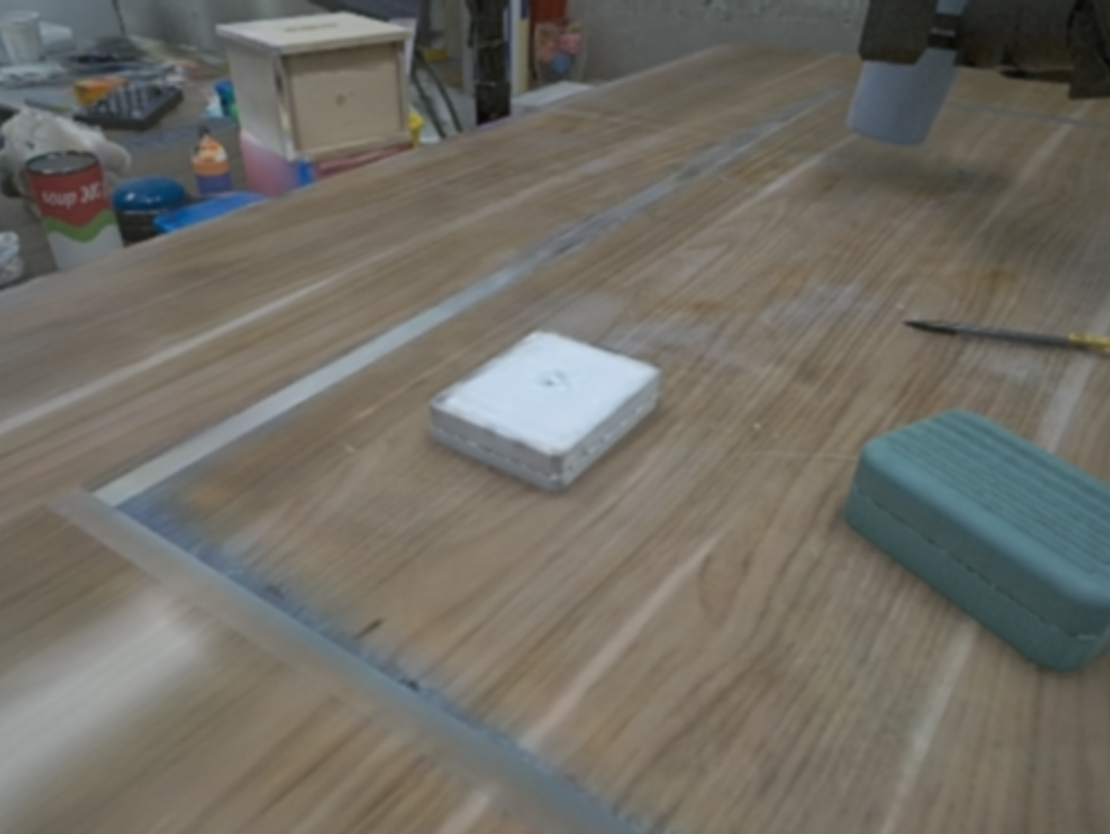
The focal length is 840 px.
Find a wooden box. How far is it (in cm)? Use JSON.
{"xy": [288, 70], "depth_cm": 82.7}
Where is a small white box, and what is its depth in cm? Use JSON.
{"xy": [565, 381], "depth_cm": 44.1}
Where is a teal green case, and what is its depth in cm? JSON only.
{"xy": [922, 493], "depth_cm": 34.1}
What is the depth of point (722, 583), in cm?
35.5
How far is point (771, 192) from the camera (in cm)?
75.2
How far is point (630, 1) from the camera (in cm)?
140.9
